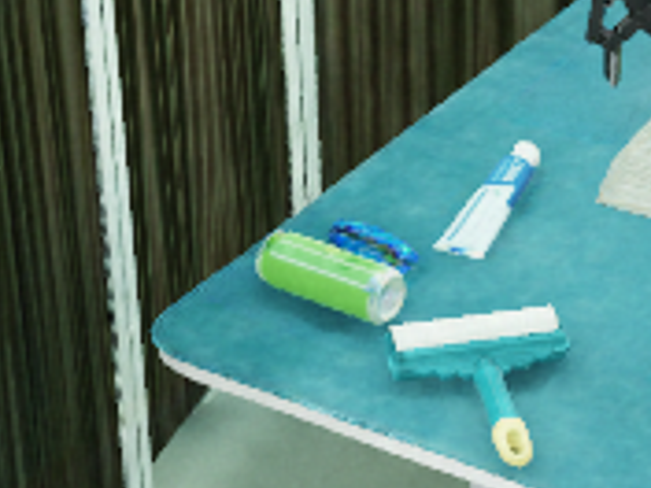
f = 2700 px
Input: i need the depth for point 475,208
[meters] No need to be exact. Return JSON.
Output: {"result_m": 2.8}
Input: Let me know the depth of point 649,5. [meters] No need to be exact. Return JSON.
Output: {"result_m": 2.5}
Input: Tell me the distance from the viewpoint to point 501,223. [meters] No need to be exact. Return JSON.
Output: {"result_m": 2.8}
